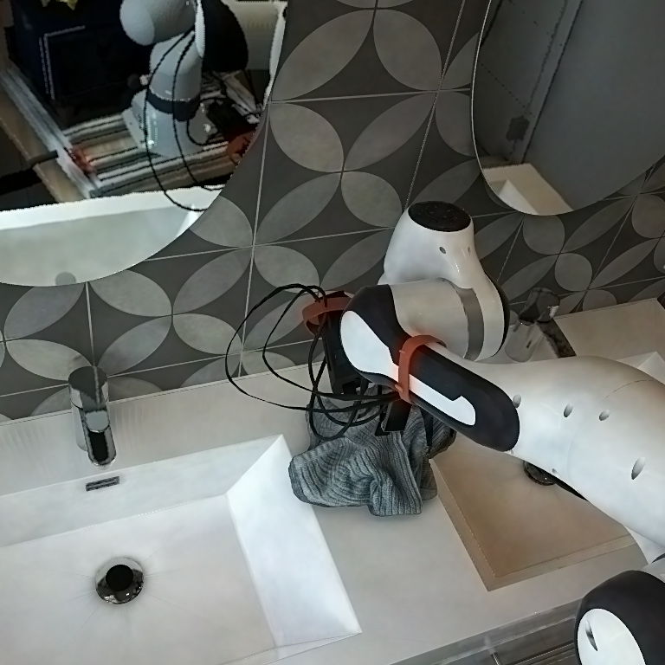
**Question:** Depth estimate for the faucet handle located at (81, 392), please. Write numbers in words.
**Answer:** One hundred seven centimetres

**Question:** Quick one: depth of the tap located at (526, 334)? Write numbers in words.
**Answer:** One hundred thirty-nine centimetres

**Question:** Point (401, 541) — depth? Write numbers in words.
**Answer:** One hundred sixteen centimetres

